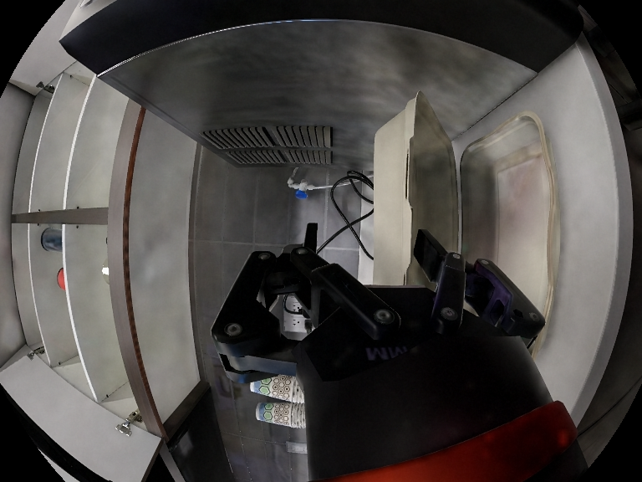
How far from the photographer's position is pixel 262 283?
0.324 ft

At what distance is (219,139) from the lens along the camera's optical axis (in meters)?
0.37

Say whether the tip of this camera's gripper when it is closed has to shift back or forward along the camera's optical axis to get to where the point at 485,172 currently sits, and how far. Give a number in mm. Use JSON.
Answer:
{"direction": "forward", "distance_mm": 64}

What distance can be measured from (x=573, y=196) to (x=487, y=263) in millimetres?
113

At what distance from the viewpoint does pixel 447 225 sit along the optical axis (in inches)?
10.36

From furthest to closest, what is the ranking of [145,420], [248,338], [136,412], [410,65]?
[136,412] → [145,420] → [410,65] → [248,338]

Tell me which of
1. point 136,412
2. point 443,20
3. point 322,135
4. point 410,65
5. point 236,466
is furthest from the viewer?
point 236,466

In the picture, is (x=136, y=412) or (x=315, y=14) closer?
(x=315, y=14)

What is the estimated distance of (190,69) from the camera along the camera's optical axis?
174 millimetres

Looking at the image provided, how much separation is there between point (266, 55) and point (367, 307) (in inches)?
8.69

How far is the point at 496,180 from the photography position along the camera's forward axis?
0.22 metres

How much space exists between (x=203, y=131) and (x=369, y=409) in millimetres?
422

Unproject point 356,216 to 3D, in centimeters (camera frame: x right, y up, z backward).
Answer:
(10.1, 7.0, -67.9)

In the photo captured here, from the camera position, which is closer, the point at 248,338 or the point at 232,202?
the point at 248,338

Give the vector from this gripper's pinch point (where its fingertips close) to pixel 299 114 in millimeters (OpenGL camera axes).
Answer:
(-62, 166, -121)

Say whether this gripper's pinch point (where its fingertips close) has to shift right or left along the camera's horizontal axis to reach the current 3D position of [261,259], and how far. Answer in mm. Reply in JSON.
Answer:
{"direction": "left", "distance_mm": 61}

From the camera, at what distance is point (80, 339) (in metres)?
0.41

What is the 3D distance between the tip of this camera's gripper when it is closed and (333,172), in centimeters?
53.7

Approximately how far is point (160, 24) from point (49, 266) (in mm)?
1034

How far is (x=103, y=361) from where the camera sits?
48.5 cm

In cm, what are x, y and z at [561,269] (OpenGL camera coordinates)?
(19.6, -2.4, -12.7)

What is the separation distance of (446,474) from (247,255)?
0.72m

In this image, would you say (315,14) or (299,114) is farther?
(299,114)

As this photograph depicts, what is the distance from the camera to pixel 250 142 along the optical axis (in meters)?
0.40

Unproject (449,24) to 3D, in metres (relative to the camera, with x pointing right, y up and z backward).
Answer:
(0.095, 0.160, -0.109)

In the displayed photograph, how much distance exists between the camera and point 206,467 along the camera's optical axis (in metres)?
0.55

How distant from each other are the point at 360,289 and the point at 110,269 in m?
0.55
